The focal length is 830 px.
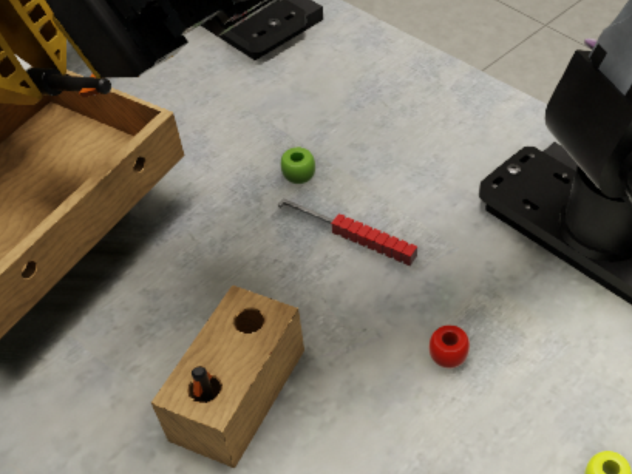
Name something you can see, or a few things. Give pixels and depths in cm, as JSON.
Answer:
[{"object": "yellow bead", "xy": [612, 468], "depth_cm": 49.8}, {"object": "pin", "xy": [54, 85], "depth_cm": 52.9}, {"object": "hook", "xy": [388, 243], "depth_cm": 63.3}, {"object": "wooden block", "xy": [254, 345], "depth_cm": 53.3}, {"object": "red bead", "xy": [447, 340], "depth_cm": 57.3}]

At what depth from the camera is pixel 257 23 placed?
0.810m

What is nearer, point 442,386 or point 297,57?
point 442,386

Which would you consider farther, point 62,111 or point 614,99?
point 62,111

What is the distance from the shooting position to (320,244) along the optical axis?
65.3 centimetres

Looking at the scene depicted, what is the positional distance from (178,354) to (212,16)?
0.900ft

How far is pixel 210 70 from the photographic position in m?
0.806

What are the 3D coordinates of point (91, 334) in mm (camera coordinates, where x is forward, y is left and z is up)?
(610, 160, -71)

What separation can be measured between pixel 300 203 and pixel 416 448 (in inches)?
9.42

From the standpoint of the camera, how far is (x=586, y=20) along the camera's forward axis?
2.079 metres

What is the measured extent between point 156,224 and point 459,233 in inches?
9.45

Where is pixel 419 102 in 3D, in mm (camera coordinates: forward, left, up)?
(759, -94, 121)

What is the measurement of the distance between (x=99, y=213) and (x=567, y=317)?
33.9 cm

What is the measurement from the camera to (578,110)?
1.707ft

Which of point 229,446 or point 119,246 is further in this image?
point 119,246

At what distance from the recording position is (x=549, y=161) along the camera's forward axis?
0.667 meters

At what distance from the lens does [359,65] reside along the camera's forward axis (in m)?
0.799

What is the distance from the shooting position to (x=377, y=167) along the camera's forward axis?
2.320 feet
